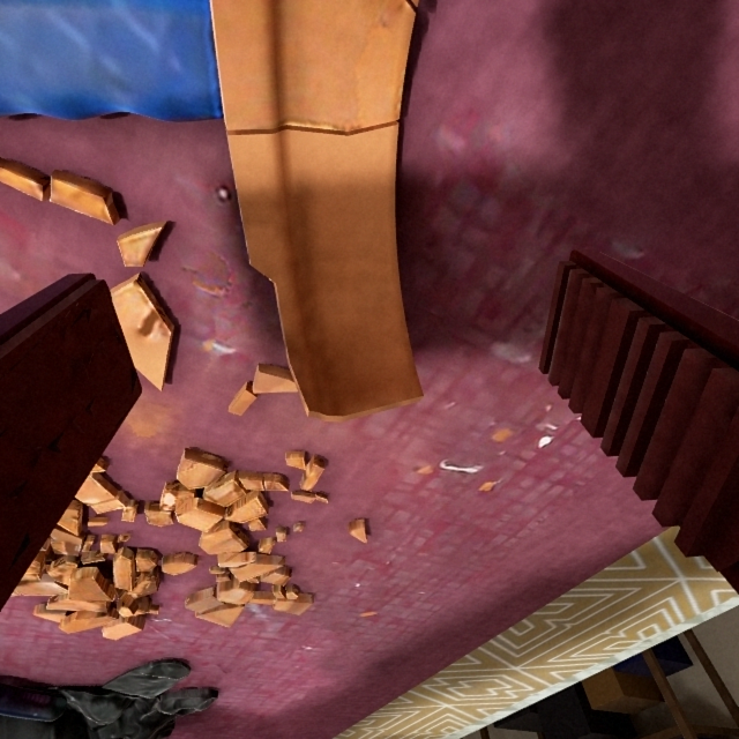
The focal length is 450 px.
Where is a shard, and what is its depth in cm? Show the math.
Position in the image: (196, 473)
Endpoints: (179, 465), (218, 477)
Span in pixels = sqrt((218 - 179)^2 + (477 - 465)^2) = 41 px
Real span ≈ 1.4 cm
Depth = focal length * real span / span in pixels = 450 * 1.4 / 41 = 15.4 cm
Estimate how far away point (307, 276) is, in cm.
10.1
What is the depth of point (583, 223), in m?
0.115
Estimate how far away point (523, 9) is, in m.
0.087
